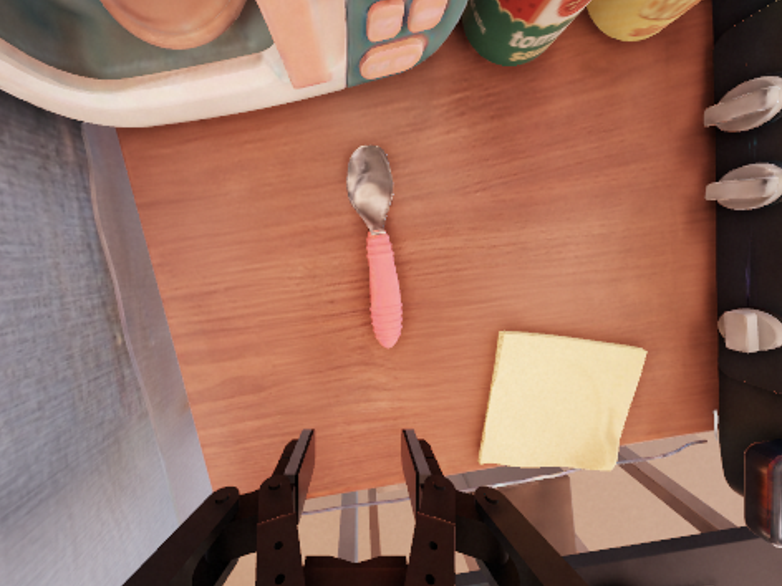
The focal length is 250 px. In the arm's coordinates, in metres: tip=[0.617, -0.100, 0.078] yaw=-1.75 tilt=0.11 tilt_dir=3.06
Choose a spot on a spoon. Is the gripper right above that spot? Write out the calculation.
Spoon: at (373, 169)
Going straight down, the gripper lands at: (358, 399)
Offset right in the image ≈ 0.009 m
Offset up in the image ≈ 0.166 m
Image right, in the arm's axes = (cos(yaw), sin(yaw)) = (cos(-1.75), sin(-1.75)) = (-0.178, -0.984)
Image up, in the arm's axes = (-sin(yaw), cos(yaw)) = (0.984, -0.178)
Move = offset right · image right + offset up · image up = 0.009 · (-0.178, -0.984) + 0.166 · (0.984, -0.178) = (0.162, -0.038) m
New position = tip + move = (0.617, -0.100) + (0.162, -0.038) = (0.779, -0.138) m
Distance to move = √(0.162² + (-0.038)²) = 0.166 m
Lined up (within 0.02 m)? 0.166 ≥ 0.02, so no
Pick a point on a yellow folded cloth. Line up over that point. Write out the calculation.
Yellow folded cloth: at (579, 422)
Going straight down, the gripper lands at: (358, 399)
Offset right in the image ≈ 0.164 m
Offset up in the image ≈ -0.014 m
Image right, in the arm's axes = (cos(yaw), sin(yaw)) = (cos(-1.75), sin(-1.75)) = (-0.178, -0.984)
Image up, in the arm's axes = (-sin(yaw), cos(yaw)) = (0.984, -0.178)
Move = offset right · image right + offset up · image up = 0.164 · (-0.178, -0.984) + (-0.014) · (0.984, -0.178) = (-0.043, -0.159) m
New position = tip + move = (0.617, -0.100) + (-0.043, -0.159) = (0.574, -0.259) m
Distance to move = √((-0.043)² + (-0.159)²) = 0.165 m
Lined up to begin with (within 0.02 m)? 0.165 ≥ 0.02, so no
